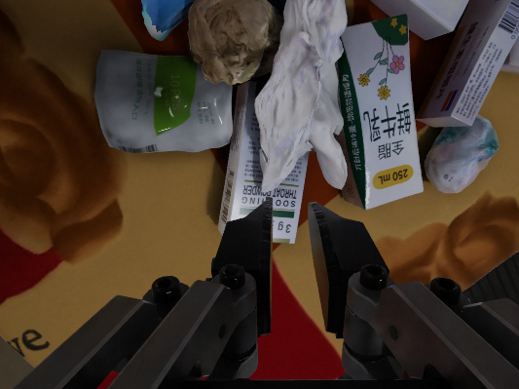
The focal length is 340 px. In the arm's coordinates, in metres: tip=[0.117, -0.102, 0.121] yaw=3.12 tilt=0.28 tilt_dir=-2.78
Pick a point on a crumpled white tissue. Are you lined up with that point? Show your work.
Crumpled white tissue: pixel (302, 108)
Where the gripper would land: (250, 168)
Offset right in the image ≈ 0.024 m
Offset up in the image ≈ 0.040 m
Image right, in the arm's axes = (cos(yaw), sin(yaw)) = (cos(3.12), sin(3.12)) = (-1.000, 0.022)
Image up, in the arm's axes = (-sin(yaw), cos(yaw)) = (-0.022, -1.000)
Move = offset right * image right + offset up * image up = 0.024 * (-1.000, 0.022) + 0.040 * (-0.022, -1.000) = (-0.025, -0.039) m
Target = tip + move = (0.117, -0.102) + (-0.025, -0.039) = (0.092, -0.141) m
Length of the move = sqrt((-0.025)^2 + (-0.039)^2) = 0.046 m
Lined up (within 0.02 m)? 0.046 >= 0.02, so no
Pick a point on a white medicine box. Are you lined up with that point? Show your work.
White medicine box: pixel (455, 107)
Where the gripper would land: (250, 168)
Offset right in the image ≈ 0.140 m
Offset up in the image ≈ 0.039 m
Image right, in the arm's axes = (cos(yaw), sin(yaw)) = (cos(3.12), sin(3.12)) = (-1.000, 0.022)
Image up, in the arm's axes = (-sin(yaw), cos(yaw)) = (-0.022, -1.000)
Move = offset right * image right + offset up * image up = 0.140 * (-1.000, 0.022) + 0.039 * (-0.022, -1.000) = (-0.141, -0.036) m
Target = tip + move = (0.117, -0.102) + (-0.141, -0.036) = (-0.024, -0.138) m
Length of the move = sqrt((-0.141)^2 + (-0.036)^2) = 0.146 m
Lined up (within 0.02 m)? 0.146 >= 0.02, so no
